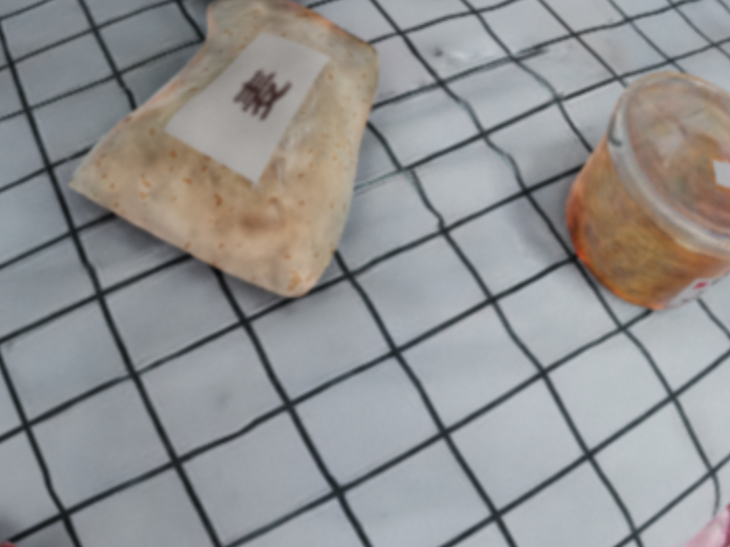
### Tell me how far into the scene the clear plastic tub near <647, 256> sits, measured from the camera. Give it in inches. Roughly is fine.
The estimated depth of the clear plastic tub near <647, 256> from the camera is 10 inches.

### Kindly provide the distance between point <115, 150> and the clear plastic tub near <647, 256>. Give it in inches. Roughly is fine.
As the crow flies, point <115, 150> to the clear plastic tub near <647, 256> is 9 inches.

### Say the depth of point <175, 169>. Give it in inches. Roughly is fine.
The camera's distance to point <175, 169> comes out to 10 inches.

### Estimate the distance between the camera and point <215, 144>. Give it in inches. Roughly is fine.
Relative to the camera, point <215, 144> sits at a depth of 10 inches.

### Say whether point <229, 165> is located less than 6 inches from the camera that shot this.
no

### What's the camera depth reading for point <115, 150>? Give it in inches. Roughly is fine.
Seen from the camera, point <115, 150> lies at a depth of 10 inches.

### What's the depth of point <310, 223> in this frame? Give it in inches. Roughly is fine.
Looking through the camera, point <310, 223> is about 10 inches away.

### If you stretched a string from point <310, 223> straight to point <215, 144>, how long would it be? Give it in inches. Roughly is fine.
Point <215, 144> lies at a distance from point <310, 223> of about 2 inches.

